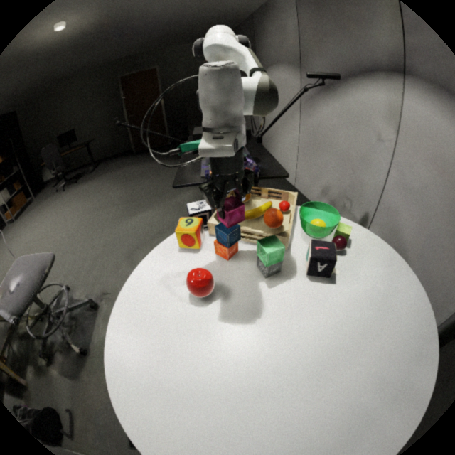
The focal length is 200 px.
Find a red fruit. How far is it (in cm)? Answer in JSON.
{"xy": [197, 284], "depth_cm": 46.0}
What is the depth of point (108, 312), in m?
1.206
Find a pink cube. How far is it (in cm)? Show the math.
Pixel: (234, 215)
Edge pixels: (223, 224), (240, 202)
Apparent span = sqrt((240 - 223)^2 + (224 - 202)^2) = 28 px
Real span: about 7.0 cm
Distance from the camera = focal length * real span / apparent span = 200 * 7.0 / 28 = 50.0 cm
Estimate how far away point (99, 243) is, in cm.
183.0
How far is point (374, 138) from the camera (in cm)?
104.7
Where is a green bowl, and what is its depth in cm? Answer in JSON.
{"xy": [313, 230], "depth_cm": 59.5}
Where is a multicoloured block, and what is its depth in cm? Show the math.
Pixel: (185, 239)
Edge pixels: (189, 217), (189, 248)
Apparent span = 248 - 217 = 31 px
Real span: about 10.2 cm
Distance from the camera = focal length * real span / apparent span = 200 * 10.2 / 31 = 65.8 cm
